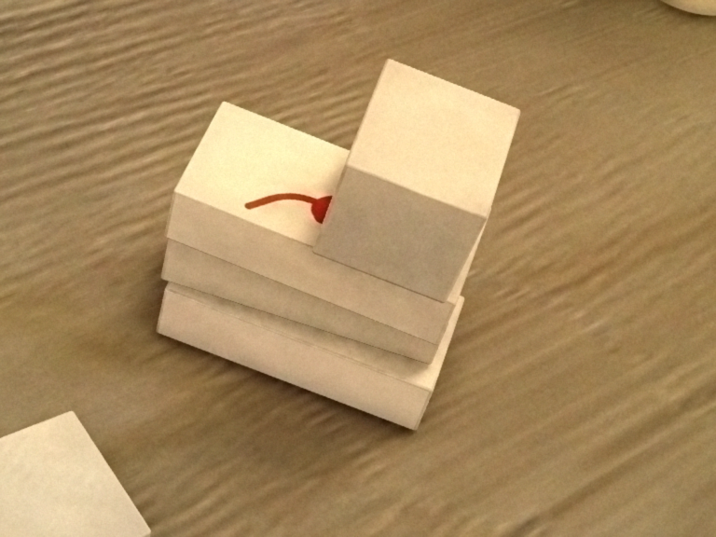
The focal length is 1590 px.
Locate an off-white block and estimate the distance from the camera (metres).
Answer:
(422, 187), 0.293 metres

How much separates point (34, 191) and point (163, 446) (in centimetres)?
7.6

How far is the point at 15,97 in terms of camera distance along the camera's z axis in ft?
1.278

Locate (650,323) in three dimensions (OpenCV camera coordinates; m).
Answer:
(0.071, 0.013, 0.387)

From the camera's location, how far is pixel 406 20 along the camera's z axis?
446 millimetres

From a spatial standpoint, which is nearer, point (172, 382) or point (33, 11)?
point (172, 382)

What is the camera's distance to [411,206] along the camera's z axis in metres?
0.295

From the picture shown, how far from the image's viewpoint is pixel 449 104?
30.7 cm

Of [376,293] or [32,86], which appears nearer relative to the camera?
[376,293]

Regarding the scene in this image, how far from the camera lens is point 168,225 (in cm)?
32.5

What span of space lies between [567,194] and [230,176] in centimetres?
11.9

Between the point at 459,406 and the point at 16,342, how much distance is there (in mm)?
98

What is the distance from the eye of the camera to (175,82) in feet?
1.334

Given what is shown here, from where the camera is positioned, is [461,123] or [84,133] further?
[84,133]

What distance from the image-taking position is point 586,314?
0.384 m

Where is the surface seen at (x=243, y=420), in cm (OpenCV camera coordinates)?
(-2.4, 3.3, 33.9)

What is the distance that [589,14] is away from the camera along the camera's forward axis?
0.468 metres

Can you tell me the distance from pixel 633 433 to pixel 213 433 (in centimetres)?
9.7
